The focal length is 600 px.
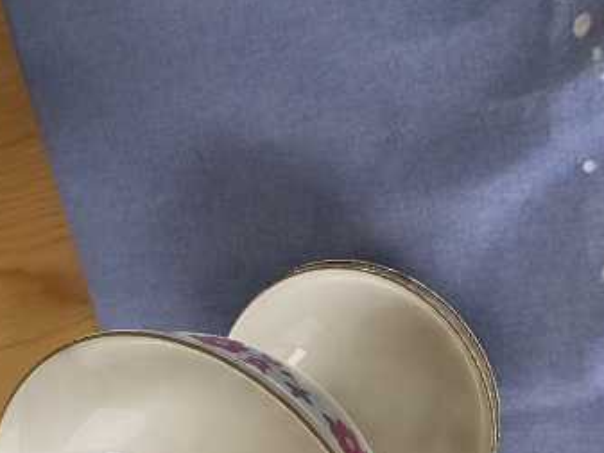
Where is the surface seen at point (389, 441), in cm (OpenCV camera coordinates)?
(3.1, 7.5, 20.9)

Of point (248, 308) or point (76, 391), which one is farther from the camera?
point (248, 308)

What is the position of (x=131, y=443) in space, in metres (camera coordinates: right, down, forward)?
(-0.038, 0.051, 0.151)

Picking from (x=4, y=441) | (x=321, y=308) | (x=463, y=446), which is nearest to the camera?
(x=4, y=441)

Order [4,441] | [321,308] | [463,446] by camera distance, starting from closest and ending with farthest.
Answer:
[4,441] < [463,446] < [321,308]

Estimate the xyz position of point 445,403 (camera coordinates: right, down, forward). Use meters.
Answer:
(0.047, 0.059, 0.197)

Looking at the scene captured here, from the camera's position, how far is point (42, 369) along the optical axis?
0.124 meters

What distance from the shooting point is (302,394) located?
0.345 ft

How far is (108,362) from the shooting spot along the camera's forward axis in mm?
132

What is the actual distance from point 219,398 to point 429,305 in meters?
0.061

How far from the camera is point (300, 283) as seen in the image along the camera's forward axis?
0.190 metres

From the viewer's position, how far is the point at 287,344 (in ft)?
0.703

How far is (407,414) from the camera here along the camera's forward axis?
0.207m

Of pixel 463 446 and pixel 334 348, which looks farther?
pixel 334 348

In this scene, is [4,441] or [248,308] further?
[248,308]

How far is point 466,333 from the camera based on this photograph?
169 mm

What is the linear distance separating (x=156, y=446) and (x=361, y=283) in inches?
2.89

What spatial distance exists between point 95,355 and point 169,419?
0.111 feet

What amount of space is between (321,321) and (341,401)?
0.101ft

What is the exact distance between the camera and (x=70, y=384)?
0.438 feet

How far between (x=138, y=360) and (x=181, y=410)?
21 millimetres

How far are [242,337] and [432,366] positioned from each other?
2.48 inches

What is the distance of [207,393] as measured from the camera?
0.145m
